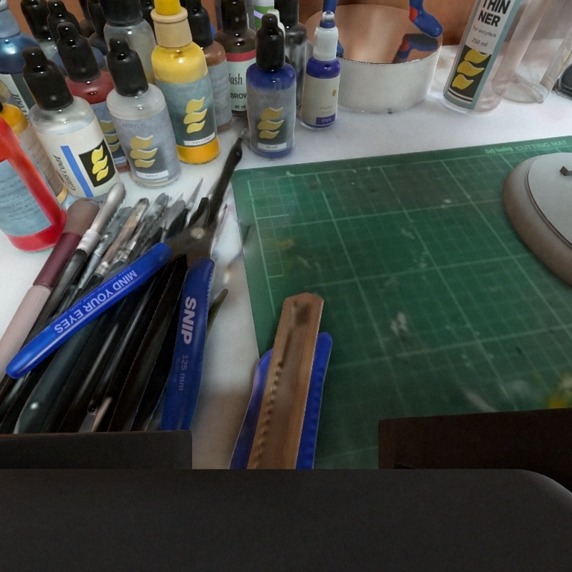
**Depth order question: does the clear bottle seen at [479, 91] come after the blue paint bottle seen at [270, 113] going away from the camera?
A) Yes
B) No**
A)

**does the blue handled nippers seen at [143, 267] sit further than 40 cm away from the lens
A) Yes
B) No**
B)

**How much more distant than the black brush seen at [124, 416] is the white paint bottle seen at [80, 137]?
A) 3.9 cm
B) 6.0 cm
C) 9.3 cm**
B)

**Can you tell how far the small ink bottle seen at [314, 96] is from the camera?
A) 28.5 cm
B) 50.1 cm**
A)

**Is the spot at [307, 448] in excess of 30 cm from the lens?
A) No
B) Yes**
A)

**Which would the camera see as farther away: the spot at [522, 332] or the spot at [205, 33]?
A) the spot at [205, 33]
B) the spot at [522, 332]**
A)

